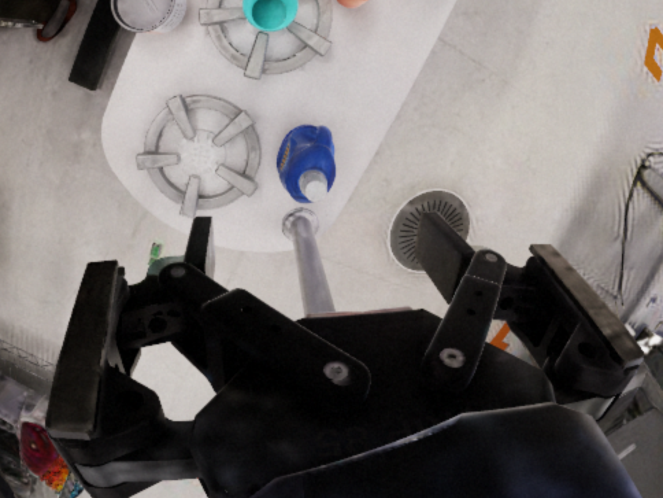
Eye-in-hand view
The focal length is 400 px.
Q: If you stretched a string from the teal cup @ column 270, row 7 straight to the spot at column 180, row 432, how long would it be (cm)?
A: About 39.1 centimeters apart.
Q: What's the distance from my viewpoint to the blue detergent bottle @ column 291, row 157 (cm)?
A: Maybe 35.7 centimeters.
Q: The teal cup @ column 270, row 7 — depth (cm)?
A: 34.4 centimeters.
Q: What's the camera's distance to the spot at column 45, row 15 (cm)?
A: That's 59.2 centimeters.
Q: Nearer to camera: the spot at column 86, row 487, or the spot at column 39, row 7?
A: That's the spot at column 86, row 487.
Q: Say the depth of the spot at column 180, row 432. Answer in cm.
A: The camera is 7.2 centimeters from the spot at column 180, row 432.
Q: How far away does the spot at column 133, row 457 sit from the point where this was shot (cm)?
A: Close to 6.4 centimeters.
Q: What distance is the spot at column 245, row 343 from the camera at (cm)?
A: 8.5 centimeters from the camera.
